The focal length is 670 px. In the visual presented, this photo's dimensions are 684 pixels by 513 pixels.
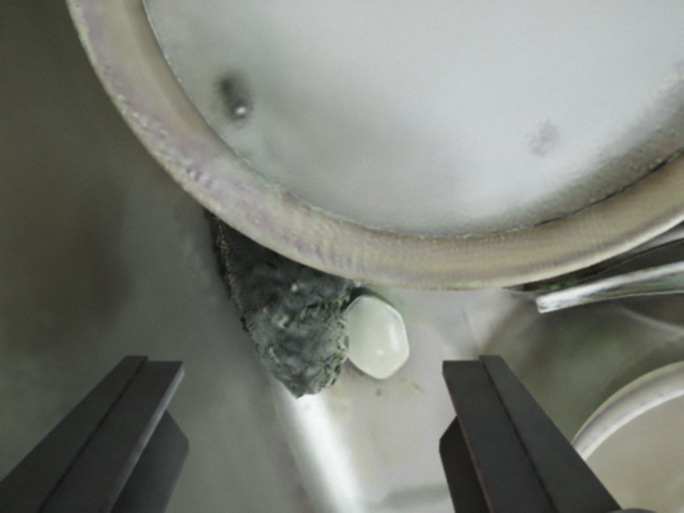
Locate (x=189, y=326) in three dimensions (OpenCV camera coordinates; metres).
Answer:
(-0.050, 0.023, 0.218)

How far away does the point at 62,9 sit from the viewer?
0.658ft

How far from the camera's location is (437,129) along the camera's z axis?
0.518 feet

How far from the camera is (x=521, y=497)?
92mm

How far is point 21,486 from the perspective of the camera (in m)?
0.09

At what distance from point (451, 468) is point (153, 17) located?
0.409ft

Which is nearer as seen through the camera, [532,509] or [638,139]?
[532,509]

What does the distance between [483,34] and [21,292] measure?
12.3 centimetres

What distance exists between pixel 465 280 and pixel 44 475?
8.7cm

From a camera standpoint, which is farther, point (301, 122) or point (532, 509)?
point (301, 122)

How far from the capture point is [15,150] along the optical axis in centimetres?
16.9

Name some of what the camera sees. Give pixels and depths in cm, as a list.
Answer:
- metal utensil (659, 284): 19.7 cm

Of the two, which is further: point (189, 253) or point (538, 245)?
point (189, 253)

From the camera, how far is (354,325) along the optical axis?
0.23m

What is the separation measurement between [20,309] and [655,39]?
15.4 cm

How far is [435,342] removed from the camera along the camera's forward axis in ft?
0.76

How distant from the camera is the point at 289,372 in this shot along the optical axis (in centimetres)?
20.7

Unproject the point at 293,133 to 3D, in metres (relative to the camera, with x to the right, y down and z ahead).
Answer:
(-0.012, -0.030, 0.165)
